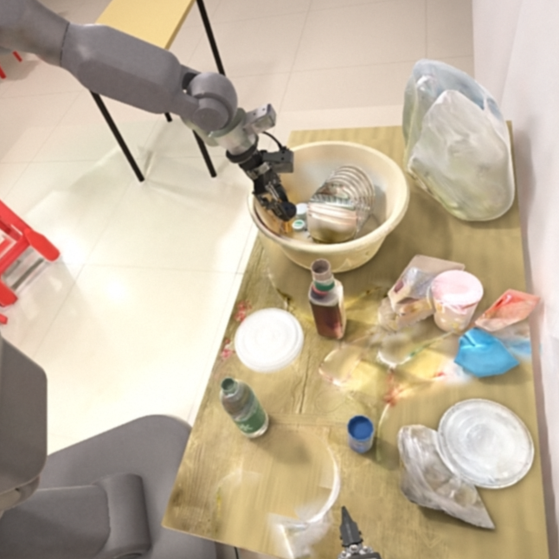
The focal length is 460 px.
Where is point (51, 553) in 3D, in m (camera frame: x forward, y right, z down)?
(1.010, -0.511, 0.613)

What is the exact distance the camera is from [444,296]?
84.5 cm

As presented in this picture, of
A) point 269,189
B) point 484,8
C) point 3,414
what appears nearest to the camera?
point 3,414

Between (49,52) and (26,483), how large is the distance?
2.155 feet

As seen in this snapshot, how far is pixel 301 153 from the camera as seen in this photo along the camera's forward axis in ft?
3.67

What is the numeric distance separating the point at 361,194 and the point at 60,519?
102.4 cm

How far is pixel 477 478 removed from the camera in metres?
0.73

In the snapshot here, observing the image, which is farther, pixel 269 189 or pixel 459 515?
pixel 269 189

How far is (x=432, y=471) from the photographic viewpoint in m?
0.74

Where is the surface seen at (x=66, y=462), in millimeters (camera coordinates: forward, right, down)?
(1326, -626, 537)

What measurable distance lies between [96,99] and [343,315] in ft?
5.91

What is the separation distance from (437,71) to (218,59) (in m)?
1.76

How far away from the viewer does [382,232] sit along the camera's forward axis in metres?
0.91

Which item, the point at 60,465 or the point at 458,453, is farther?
the point at 60,465

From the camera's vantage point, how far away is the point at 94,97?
6.932ft

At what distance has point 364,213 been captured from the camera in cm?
103.6

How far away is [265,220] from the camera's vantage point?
1065 mm
